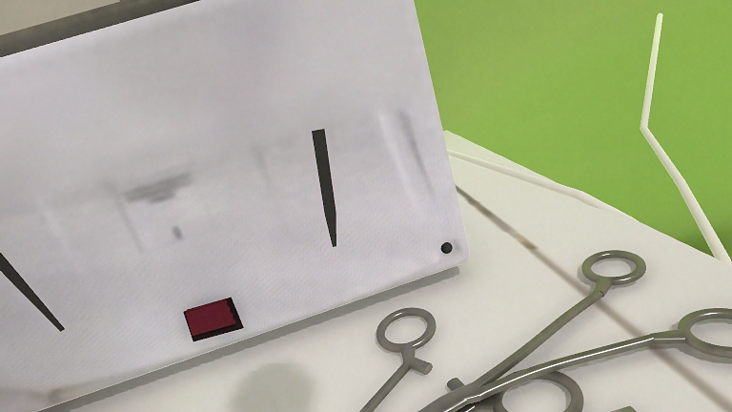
The real-world distance between the spot at pixel [81, 265] and the metal forceps at [683, 335] is approximately 241 mm.
Between the spot at pixel [575, 401] and the spot at pixel [126, 364], the one more in the foreground is the spot at pixel [575, 401].
In this photo, of the metal forceps at [683, 335] and the spot at pixel [416, 253], the more distant one is the spot at pixel [416, 253].
From the viewpoint of this photo, the spot at pixel [21, 286] is 213 mm away.
The estimated depth of the spot at pixel [340, 106] from the camera is 215 mm.
Looking through the camera, the spot at pixel [207, 30] is about 196 mm away.
The straight-line distance between the spot at pixel [207, 30] and the spot at pixel [416, 253] is 137 mm.
